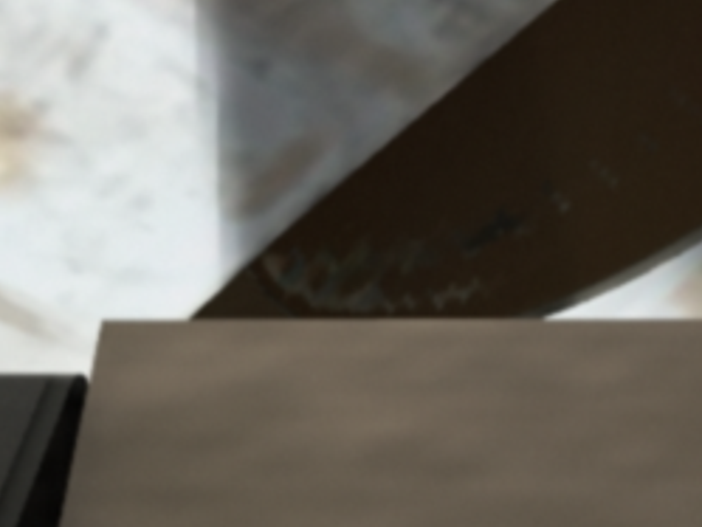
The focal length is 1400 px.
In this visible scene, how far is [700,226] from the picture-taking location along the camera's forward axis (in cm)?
20.6

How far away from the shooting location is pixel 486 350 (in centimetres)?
9.0

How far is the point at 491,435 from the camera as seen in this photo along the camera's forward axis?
0.280 feet

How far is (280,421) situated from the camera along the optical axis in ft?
0.284

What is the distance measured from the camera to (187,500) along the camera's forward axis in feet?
0.272

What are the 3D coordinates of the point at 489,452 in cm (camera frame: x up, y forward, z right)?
(-1.2, 8.5, 0.8)

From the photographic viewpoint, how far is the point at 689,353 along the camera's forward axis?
3.52 inches

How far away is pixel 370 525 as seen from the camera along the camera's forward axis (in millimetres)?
81

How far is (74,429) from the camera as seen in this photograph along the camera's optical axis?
0.286ft

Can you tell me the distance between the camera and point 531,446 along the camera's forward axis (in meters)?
0.085
